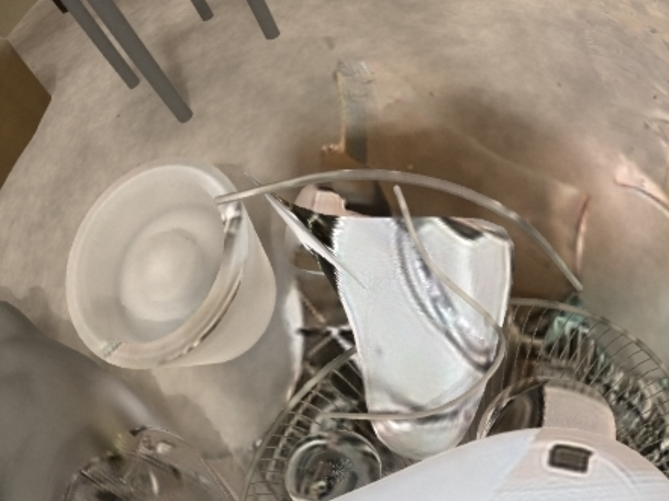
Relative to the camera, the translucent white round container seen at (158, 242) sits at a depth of 25.8 centimetres.
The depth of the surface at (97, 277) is 25.4 centimetres.
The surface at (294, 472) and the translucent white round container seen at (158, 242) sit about 19.1 centimetres from each other.
